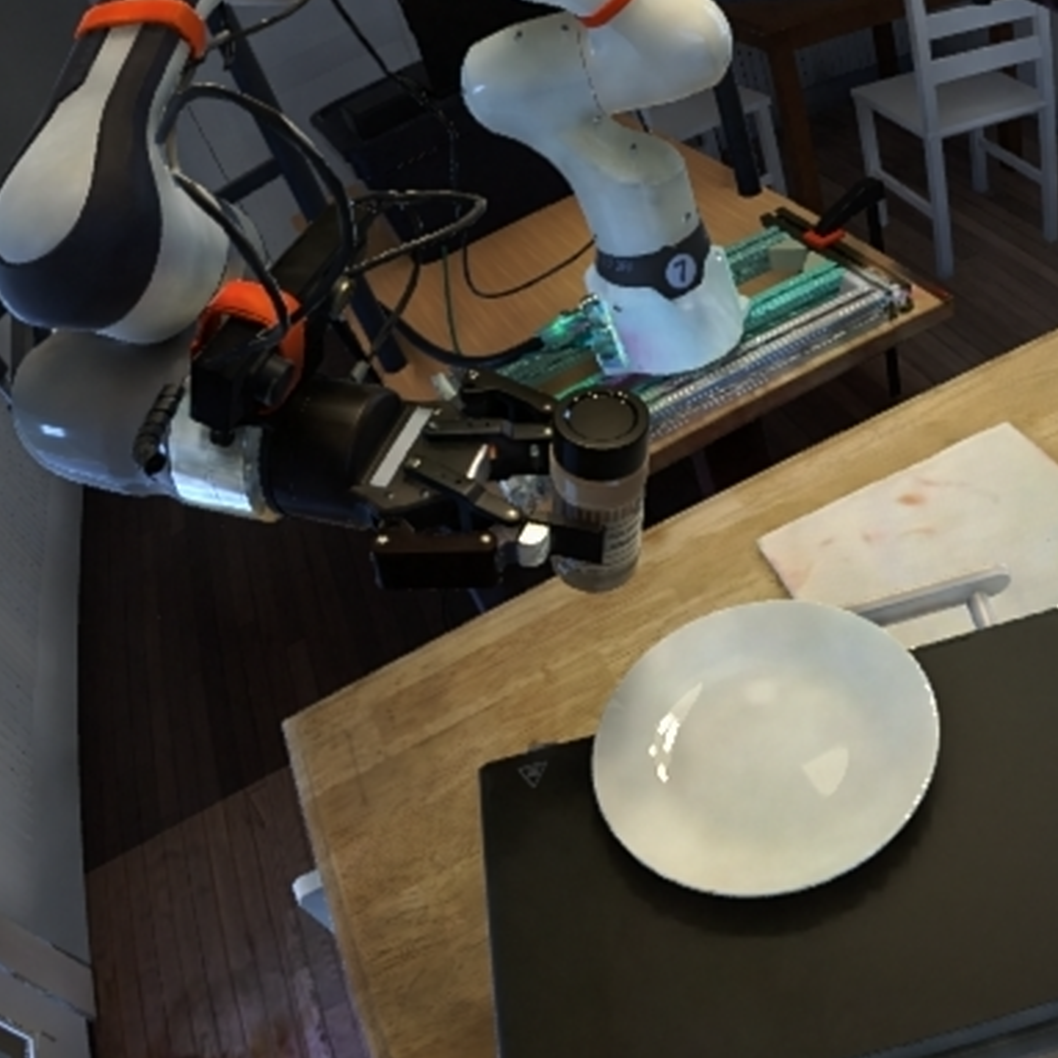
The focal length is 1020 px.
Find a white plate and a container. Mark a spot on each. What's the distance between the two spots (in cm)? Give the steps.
White plate: at (755, 802), depth ~ 48.7 cm
Container: at (587, 495), depth ~ 45.2 cm
Offset in the image plane ~ 16.4 cm
Depth offset = 48.7 - 45.2 = 3.5 cm
Distance = sqrt(offset in the image plane**2 + depth offset**2) = sqrt(16.4**2 + 3.5**2) = 16.8 cm
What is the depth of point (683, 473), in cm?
231.7
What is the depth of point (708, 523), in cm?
90.7
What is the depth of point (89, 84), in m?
0.391
